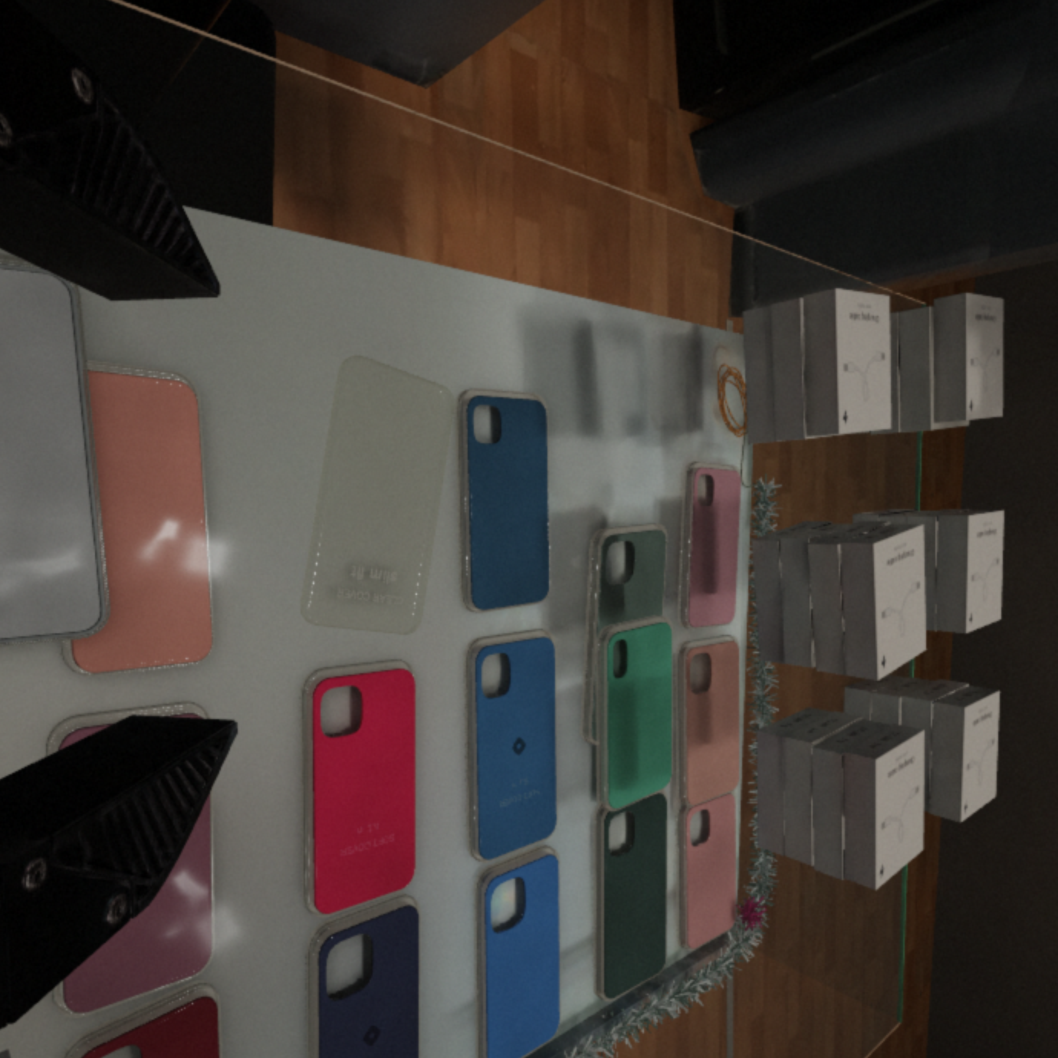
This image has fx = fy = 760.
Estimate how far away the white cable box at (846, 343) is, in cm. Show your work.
True size: about 7.9 cm
Edges: (845, 290), (850, 432)
Size in the image = sqrt((850 - 845)^2 + (432 - 290)^2) = 142 px
Distance = focal length * true size / size in the image = 760 * 7.9 / 142 = 42.3 cm
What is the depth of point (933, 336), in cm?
49.9
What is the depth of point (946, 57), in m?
1.523
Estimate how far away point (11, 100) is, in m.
0.109
